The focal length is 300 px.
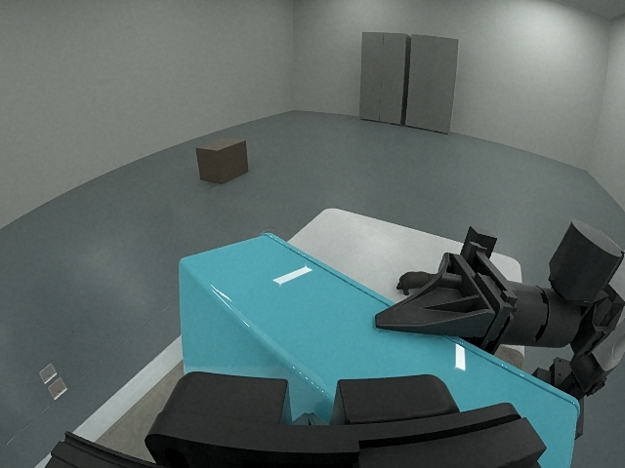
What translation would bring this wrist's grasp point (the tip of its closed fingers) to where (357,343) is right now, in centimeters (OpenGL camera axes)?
(2.9, 3.4, -2.8)

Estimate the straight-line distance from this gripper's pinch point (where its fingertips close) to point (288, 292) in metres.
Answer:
0.089

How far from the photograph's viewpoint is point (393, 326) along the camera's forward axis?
175 millimetres

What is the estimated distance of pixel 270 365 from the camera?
0.511ft

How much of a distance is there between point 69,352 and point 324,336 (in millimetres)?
1662

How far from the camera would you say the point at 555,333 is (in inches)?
7.39

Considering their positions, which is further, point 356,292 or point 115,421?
point 115,421

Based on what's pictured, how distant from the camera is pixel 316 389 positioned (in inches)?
5.26

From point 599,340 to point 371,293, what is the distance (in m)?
0.245

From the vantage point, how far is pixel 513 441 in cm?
2.9

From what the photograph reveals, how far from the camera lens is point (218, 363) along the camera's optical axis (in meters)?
0.203

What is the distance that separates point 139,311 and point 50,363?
61.6 cm

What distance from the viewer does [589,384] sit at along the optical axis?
29.7 centimetres

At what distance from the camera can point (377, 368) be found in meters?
0.148

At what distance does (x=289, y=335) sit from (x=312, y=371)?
0.029 metres

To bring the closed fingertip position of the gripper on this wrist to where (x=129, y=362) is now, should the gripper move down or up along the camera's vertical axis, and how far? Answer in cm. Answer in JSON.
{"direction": "down", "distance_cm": 50.2}

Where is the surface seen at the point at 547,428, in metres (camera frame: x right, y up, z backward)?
(0.131, -0.108, -0.103)

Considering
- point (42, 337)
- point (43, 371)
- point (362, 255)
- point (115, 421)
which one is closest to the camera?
point (115, 421)

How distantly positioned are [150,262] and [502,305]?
78.91 inches

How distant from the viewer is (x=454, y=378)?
0.143 meters

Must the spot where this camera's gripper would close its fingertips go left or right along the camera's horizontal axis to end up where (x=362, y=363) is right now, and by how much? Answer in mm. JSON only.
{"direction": "right", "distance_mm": 30}

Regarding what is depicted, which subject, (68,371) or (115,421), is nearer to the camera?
(115,421)

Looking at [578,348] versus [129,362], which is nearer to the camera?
[578,348]

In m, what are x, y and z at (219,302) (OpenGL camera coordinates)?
(-0.061, -0.045, -0.185)

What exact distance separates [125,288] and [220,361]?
1735 mm

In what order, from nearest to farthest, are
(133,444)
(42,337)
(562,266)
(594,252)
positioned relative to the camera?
1. (594,252)
2. (562,266)
3. (133,444)
4. (42,337)

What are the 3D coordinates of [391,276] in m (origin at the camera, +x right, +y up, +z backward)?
(0.160, -0.086, -0.586)
